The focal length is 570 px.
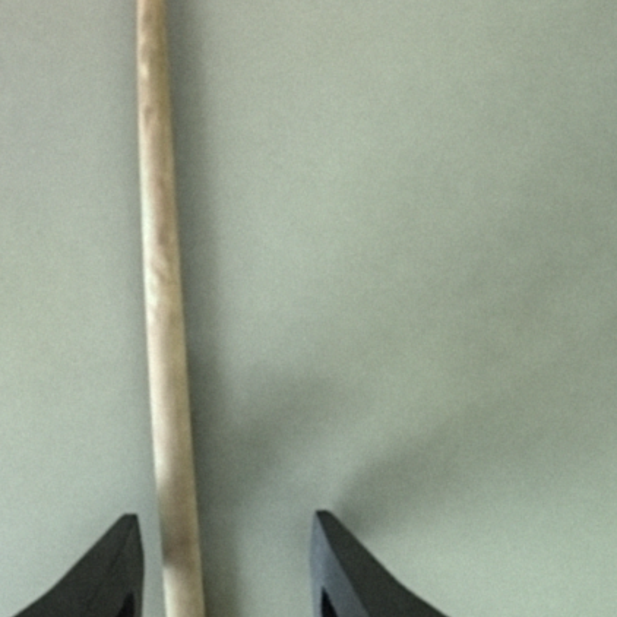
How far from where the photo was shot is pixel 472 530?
0.110 metres

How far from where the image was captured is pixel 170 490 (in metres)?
0.099

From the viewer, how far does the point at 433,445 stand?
0.108 m

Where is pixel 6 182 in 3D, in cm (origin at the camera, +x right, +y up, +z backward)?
(-5.9, 2.7, -10.0)

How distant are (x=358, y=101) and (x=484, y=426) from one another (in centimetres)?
6.6

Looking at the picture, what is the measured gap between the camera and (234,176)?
0.333 ft

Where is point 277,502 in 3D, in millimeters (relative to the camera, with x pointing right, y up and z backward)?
(-6, -38, -108)

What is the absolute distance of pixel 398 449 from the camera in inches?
4.24

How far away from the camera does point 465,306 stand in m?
0.105

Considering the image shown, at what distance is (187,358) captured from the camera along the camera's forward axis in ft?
0.343

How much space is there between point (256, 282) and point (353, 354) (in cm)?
2.2

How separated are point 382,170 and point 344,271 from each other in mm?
20

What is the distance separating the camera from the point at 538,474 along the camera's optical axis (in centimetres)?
10.9

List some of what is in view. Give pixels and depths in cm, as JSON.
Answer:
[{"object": "wooden chopstick", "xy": [170, 448], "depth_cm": 9.8}]

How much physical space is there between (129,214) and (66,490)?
0.059 metres
